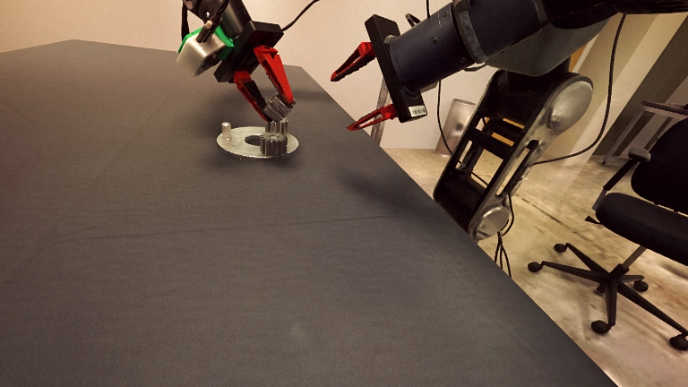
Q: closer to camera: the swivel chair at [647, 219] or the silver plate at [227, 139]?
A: silver plate
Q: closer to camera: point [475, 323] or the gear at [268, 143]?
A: point [475, 323]
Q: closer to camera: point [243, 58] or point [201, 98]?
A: point [243, 58]
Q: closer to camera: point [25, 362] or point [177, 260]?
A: point [25, 362]
